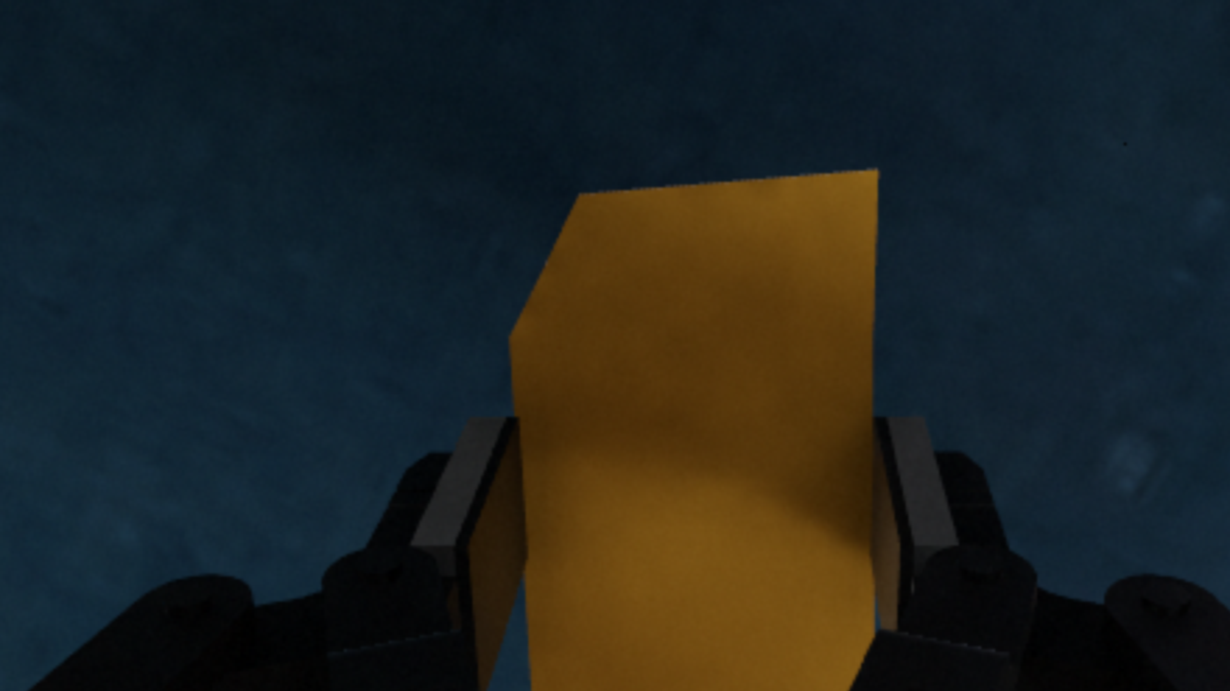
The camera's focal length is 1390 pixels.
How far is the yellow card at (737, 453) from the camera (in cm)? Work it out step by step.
Real size ≈ 4.8 cm
Edges: (523, 452), (872, 454)
Size in the image = √((872 − 523)² + (454 − 452)²) = 349 px
Depth = focal length × real size ÷ size in the image = 1390 × 4.8 ÷ 349 = 19.1 cm
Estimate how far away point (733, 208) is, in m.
0.177
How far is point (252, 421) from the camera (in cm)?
34.9
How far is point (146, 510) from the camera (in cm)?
35.7
